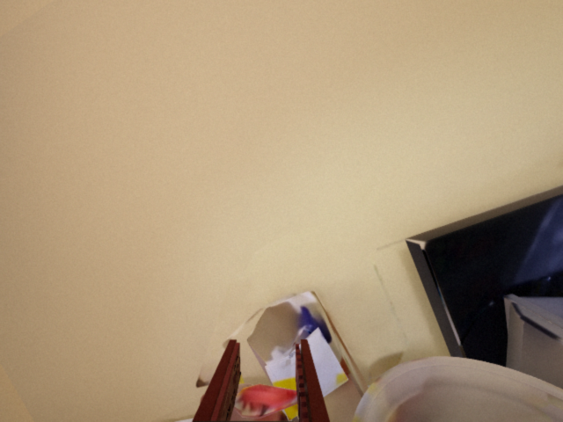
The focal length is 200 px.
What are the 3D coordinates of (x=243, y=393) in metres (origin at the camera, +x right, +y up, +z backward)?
(-0.019, -0.089, -0.098)

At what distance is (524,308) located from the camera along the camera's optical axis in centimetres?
16.2

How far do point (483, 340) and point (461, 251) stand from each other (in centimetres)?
9.3

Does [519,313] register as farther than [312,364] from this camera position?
Yes

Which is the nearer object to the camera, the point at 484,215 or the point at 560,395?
the point at 560,395

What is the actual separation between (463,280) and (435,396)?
0.098 metres

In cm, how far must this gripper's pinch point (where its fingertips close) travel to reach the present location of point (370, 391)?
9.9

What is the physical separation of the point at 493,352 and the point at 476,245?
10.9 centimetres

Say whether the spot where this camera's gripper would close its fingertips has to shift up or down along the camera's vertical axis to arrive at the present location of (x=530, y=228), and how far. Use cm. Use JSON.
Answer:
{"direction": "up", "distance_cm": 6.8}

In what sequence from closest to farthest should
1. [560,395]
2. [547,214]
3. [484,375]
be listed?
1. [560,395]
2. [484,375]
3. [547,214]

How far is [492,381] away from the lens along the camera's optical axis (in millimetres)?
139

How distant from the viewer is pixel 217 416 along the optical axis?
0.073 meters

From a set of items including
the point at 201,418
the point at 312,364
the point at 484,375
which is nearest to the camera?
the point at 201,418

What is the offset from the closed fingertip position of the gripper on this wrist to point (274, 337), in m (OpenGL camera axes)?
(0.000, -0.050, -0.099)

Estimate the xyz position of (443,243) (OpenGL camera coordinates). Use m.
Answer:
(0.146, -0.030, -0.180)

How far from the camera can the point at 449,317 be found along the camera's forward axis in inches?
7.44

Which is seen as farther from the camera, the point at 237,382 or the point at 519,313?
the point at 519,313

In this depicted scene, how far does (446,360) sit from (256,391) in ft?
0.500

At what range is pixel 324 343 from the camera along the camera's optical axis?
0.185 m

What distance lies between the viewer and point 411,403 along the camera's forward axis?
0.153 m

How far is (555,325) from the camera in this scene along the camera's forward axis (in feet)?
0.464

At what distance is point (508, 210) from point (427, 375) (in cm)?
15.9

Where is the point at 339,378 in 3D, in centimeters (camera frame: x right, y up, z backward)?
(5.4, -15.4, -18.4)

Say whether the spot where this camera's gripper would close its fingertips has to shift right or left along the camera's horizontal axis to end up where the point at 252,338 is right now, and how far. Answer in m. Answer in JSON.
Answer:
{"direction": "left", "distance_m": 0.025}

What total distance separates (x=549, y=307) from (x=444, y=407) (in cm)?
11.5

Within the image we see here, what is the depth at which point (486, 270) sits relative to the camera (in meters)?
0.182

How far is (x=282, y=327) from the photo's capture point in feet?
0.715
